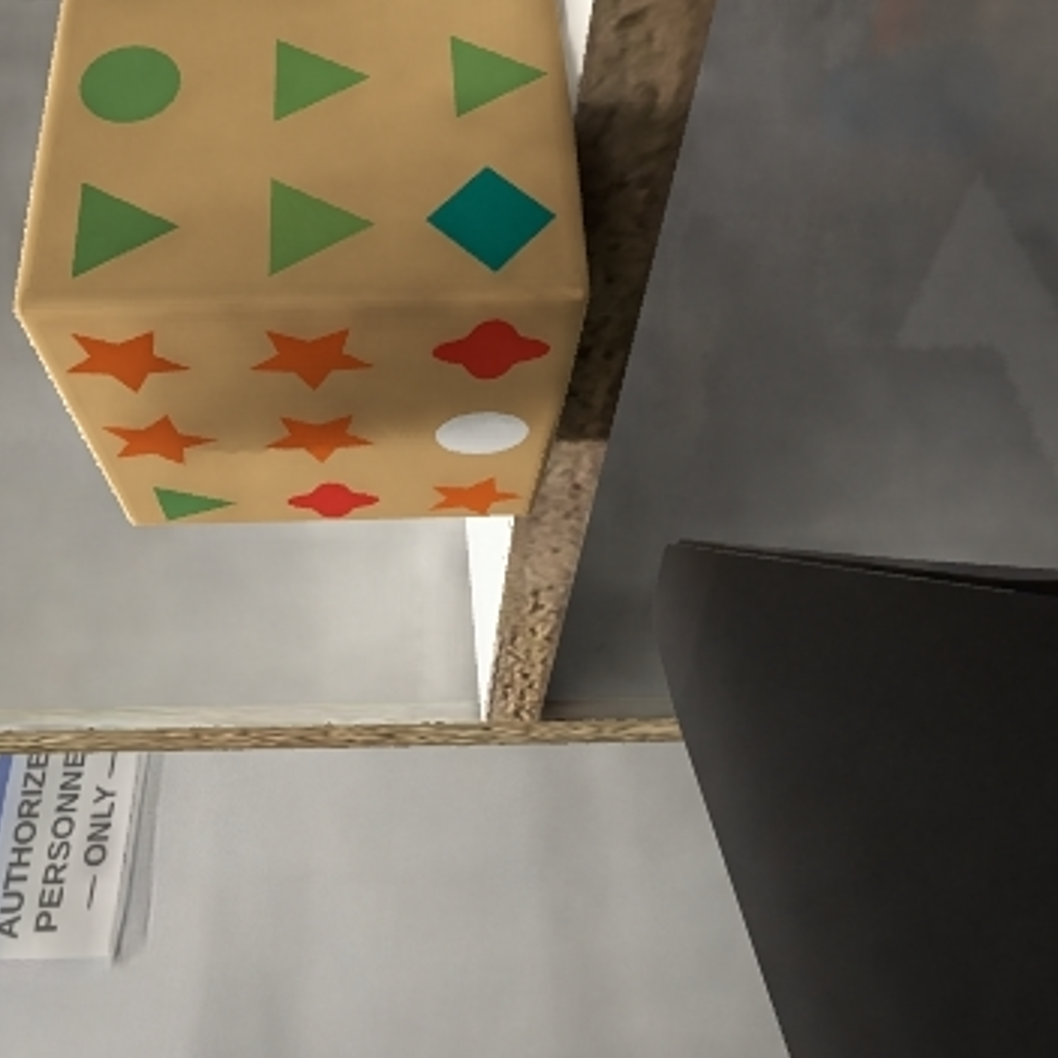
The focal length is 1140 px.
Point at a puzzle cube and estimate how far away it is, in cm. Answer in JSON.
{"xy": [241, 154], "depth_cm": 11.9}
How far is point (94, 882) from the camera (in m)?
1.198
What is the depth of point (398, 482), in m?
0.149
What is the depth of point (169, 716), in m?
0.250
